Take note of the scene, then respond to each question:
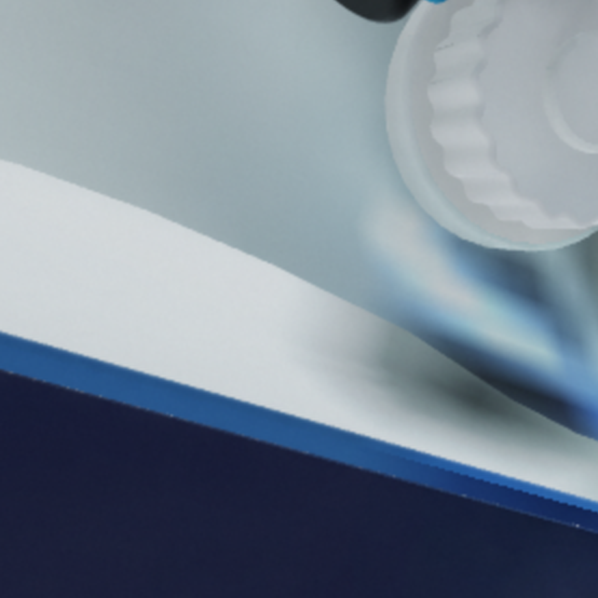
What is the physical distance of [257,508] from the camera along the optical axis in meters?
0.135

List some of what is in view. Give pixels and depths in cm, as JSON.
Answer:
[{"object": "white dial", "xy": [538, 152], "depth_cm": 12.4}]

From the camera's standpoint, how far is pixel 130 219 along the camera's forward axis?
0.436ft

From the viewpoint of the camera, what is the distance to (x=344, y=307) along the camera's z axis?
14.1 centimetres

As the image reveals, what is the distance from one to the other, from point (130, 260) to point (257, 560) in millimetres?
40

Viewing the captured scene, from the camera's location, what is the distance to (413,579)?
5.59 inches

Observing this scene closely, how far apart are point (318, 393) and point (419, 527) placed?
0.023 meters

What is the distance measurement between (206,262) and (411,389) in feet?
0.107

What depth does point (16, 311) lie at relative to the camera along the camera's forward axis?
5.07 inches

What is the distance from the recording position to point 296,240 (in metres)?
0.139

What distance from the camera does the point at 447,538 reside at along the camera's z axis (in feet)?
0.469

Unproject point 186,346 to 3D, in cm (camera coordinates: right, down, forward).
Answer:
(-1.4, 0.6, 13.5)

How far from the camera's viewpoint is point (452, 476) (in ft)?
0.469

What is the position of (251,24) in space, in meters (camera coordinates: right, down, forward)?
(-0.005, -0.033, 0.133)
